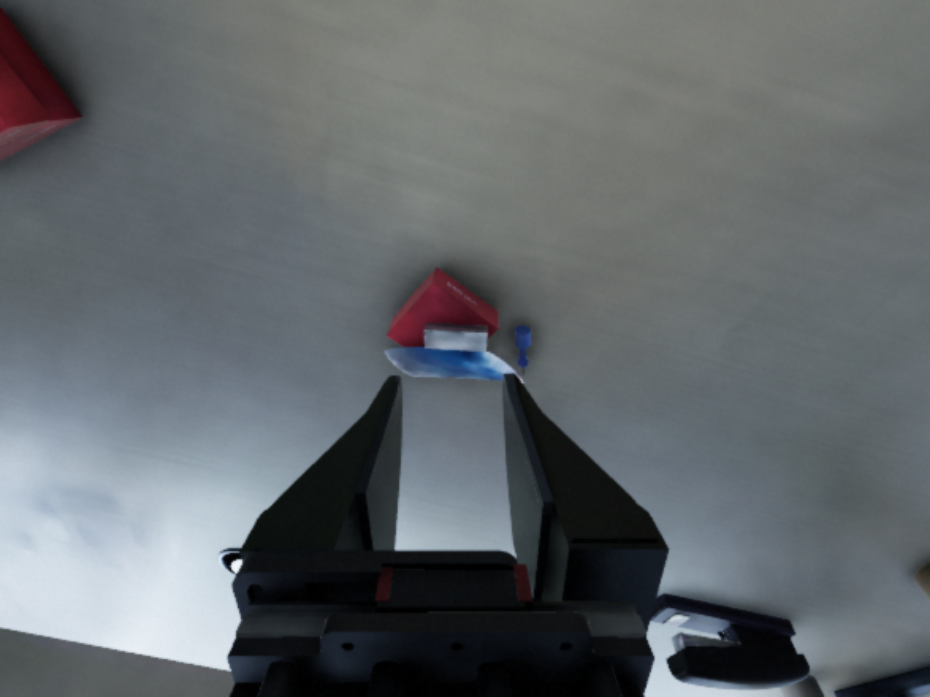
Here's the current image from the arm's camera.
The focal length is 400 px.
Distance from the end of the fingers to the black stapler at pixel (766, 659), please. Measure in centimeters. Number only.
39.4
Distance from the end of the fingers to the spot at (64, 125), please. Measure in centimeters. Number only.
20.4
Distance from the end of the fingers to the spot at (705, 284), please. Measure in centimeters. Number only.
13.2
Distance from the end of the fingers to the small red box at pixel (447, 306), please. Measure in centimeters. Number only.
4.6
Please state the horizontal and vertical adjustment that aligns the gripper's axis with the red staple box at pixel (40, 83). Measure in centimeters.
16.3 left; 12.1 up
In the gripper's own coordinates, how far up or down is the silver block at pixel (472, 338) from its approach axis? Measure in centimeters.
1.4 up
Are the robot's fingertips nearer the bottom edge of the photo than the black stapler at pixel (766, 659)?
no
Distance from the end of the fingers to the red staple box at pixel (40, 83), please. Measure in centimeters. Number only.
20.7
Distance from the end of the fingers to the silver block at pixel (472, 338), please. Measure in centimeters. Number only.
3.6
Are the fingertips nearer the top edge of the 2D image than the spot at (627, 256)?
no
